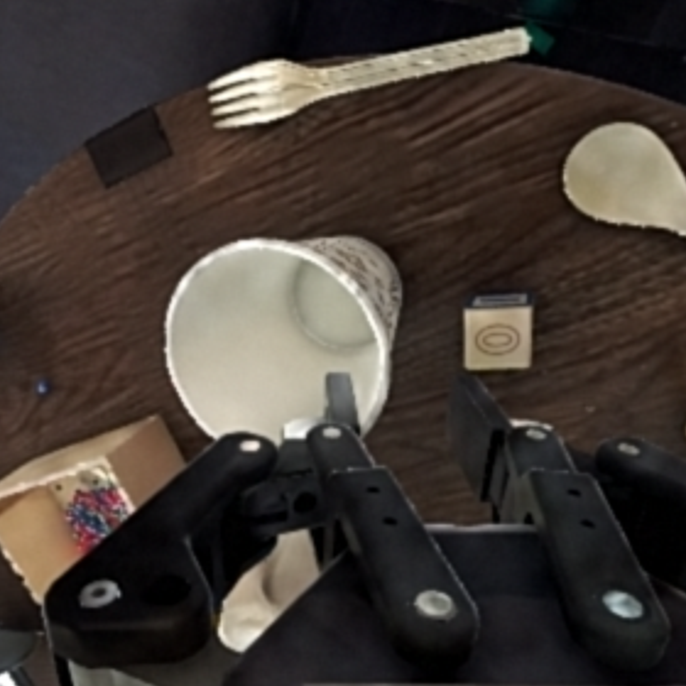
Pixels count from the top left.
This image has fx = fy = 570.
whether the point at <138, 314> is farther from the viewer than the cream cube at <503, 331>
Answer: Yes
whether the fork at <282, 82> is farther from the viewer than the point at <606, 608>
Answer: Yes
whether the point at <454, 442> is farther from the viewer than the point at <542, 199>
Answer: No
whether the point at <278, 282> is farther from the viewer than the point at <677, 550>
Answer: Yes
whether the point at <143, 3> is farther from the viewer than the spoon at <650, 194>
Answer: Yes
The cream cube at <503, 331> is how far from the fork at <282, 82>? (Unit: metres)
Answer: About 0.155 m
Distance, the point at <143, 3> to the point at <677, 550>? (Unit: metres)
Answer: About 1.098 m
